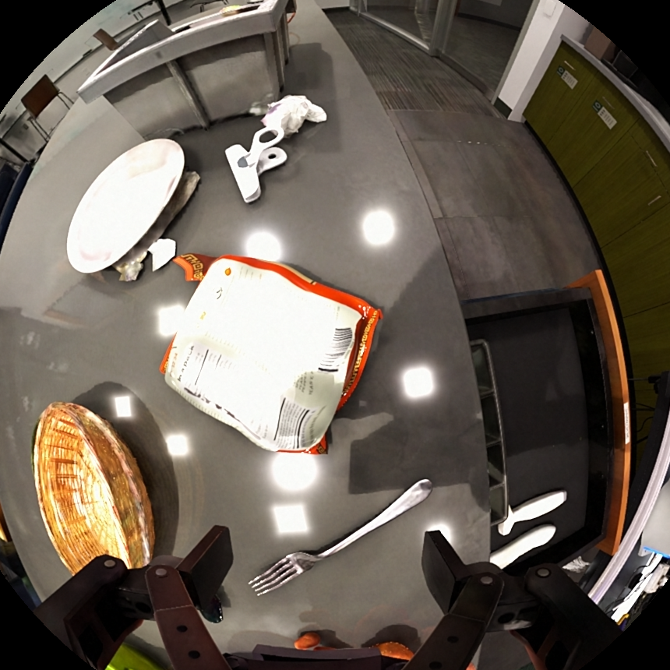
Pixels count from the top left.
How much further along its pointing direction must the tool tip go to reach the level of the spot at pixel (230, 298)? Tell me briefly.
About 9.2 cm, forward only.
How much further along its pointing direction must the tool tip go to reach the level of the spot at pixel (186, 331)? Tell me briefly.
About 8.7 cm, forward only.
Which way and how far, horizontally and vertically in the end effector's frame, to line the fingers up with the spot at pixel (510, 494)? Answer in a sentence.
Shift 26.7 cm right and 11.0 cm down.
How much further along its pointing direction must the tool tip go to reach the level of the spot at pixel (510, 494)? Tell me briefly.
About 23.0 cm, forward only.
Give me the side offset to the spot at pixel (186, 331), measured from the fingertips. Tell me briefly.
Estimate: 11.9 cm left.
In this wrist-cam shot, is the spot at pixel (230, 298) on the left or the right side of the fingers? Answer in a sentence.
It's left for the spot at pixel (230, 298).
